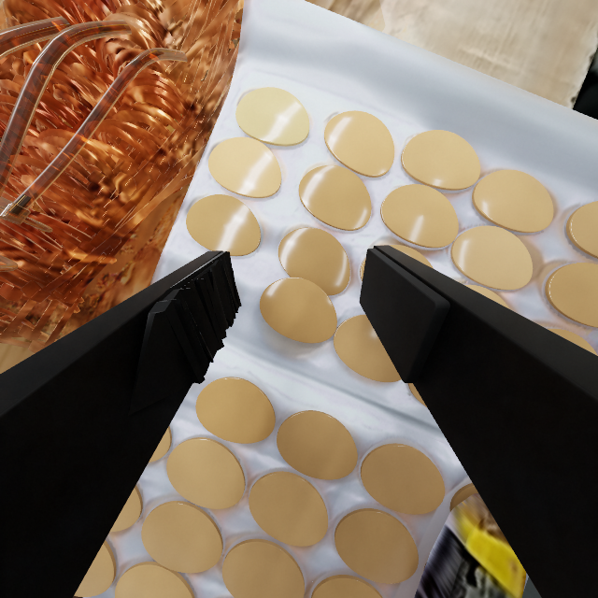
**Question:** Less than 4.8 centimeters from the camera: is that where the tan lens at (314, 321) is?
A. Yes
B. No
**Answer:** B. No

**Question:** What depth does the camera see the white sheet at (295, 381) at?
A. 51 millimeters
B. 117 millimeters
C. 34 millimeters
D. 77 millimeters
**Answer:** B. 117 millimeters

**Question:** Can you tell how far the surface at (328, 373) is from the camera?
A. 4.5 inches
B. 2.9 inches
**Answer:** A. 4.5 inches

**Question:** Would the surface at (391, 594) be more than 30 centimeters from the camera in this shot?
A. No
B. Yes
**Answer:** A. No

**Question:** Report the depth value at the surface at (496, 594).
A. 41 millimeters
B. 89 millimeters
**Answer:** B. 89 millimeters

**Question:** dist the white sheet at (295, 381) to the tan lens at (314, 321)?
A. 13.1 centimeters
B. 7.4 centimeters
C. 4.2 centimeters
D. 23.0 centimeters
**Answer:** C. 4.2 centimeters

